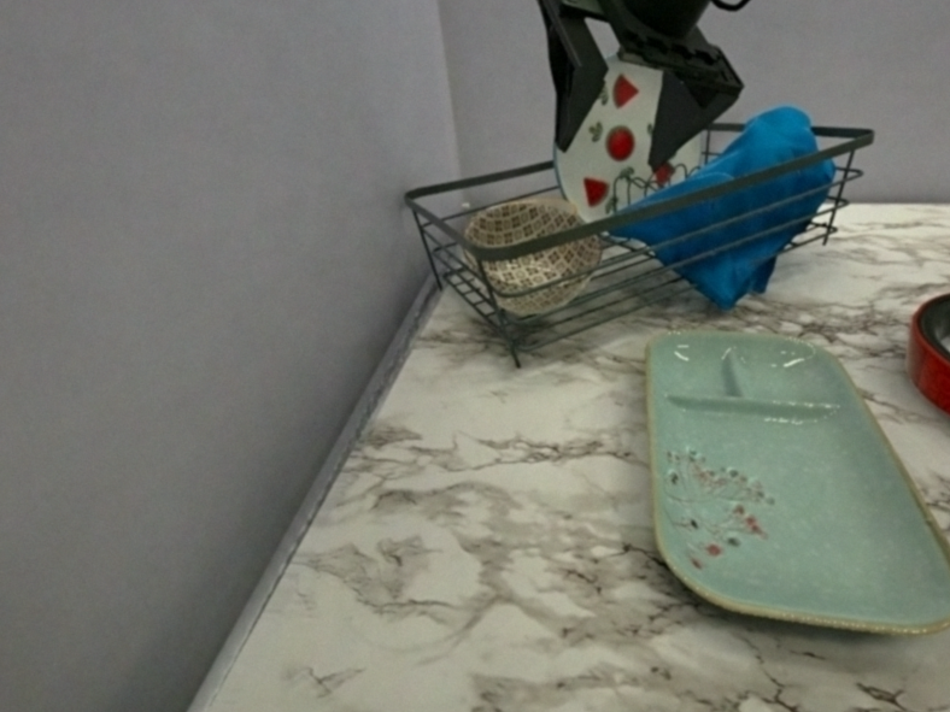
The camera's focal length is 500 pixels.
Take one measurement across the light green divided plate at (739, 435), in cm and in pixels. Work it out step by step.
True size ≈ 13.7 cm
Edge pixels: (651, 482), (913, 482)
Apparent size = 913 − 651 = 262 px
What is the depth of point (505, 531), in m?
0.282
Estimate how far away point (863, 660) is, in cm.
22.0
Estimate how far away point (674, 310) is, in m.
0.475
